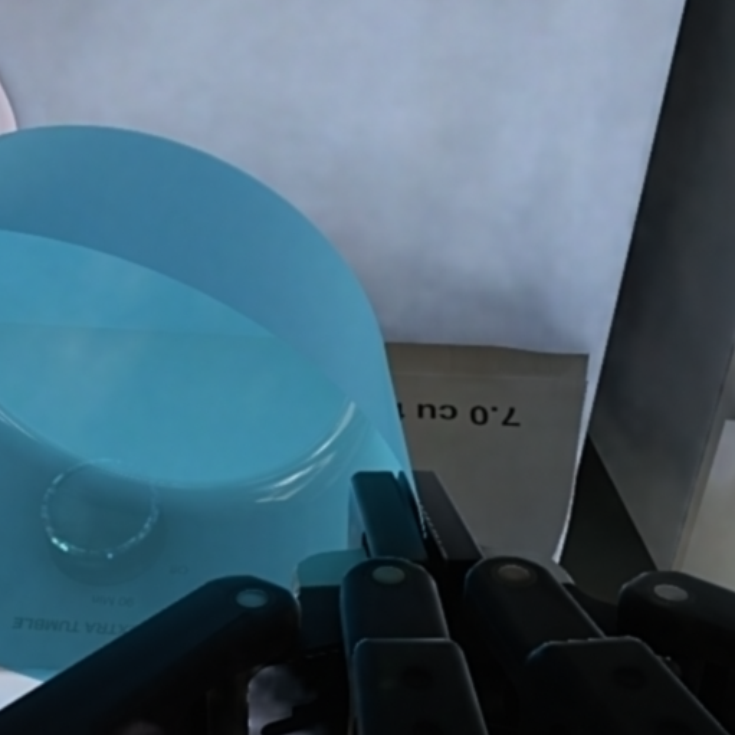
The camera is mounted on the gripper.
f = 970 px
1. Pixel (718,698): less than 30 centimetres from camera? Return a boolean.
true
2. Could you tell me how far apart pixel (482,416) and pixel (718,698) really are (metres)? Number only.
0.319
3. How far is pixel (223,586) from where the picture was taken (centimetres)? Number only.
11.9
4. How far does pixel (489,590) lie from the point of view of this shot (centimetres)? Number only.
12.2
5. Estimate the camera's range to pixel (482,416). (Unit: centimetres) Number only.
44.7
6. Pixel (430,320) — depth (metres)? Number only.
0.473
